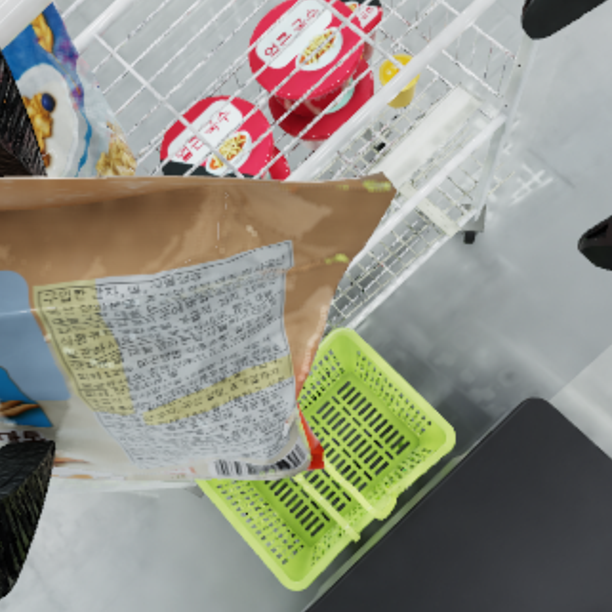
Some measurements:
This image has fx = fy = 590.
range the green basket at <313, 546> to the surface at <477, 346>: 46.7 centimetres
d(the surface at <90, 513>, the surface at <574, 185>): 110.5 centimetres
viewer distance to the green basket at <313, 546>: 100.8 centimetres
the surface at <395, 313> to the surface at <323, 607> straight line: 54.5 centimetres
